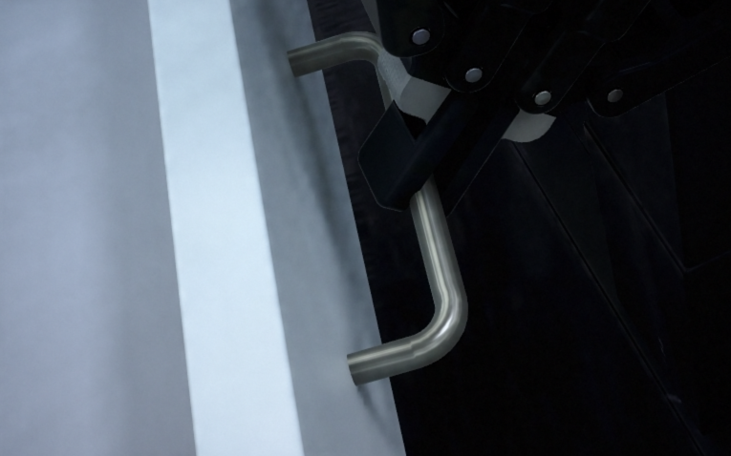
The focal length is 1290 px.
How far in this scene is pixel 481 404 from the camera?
1.132 metres

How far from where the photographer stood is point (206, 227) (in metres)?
0.244

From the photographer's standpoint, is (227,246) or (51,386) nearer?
(227,246)

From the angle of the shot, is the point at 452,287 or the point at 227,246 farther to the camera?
the point at 452,287

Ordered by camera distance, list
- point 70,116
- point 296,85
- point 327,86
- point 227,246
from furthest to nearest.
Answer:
point 327,86
point 70,116
point 296,85
point 227,246

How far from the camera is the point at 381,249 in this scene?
125.4 centimetres

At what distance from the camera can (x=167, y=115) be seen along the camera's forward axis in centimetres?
26.3

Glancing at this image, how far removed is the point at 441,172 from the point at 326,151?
0.068 m

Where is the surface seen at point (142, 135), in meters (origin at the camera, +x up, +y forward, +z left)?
(0.030, 0.423, 0.073)

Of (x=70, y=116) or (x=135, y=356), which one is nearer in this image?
(x=135, y=356)

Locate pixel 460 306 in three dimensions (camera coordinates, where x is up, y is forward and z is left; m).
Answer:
(-0.018, 0.298, -0.022)

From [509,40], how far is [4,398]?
18.7 cm

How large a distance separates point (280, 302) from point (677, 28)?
13.5 cm

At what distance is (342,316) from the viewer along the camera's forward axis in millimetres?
311

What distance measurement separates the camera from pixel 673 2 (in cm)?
32.1

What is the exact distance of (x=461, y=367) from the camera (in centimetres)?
115.8

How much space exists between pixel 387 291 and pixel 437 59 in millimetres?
934

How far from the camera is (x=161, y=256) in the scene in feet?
1.287

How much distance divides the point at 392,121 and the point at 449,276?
45 millimetres

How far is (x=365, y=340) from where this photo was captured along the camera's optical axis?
1.124ft

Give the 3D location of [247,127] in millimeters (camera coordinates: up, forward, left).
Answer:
(20, 256, 24)

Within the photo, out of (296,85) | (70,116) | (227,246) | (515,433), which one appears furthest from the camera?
(515,433)

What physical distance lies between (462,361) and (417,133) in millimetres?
852
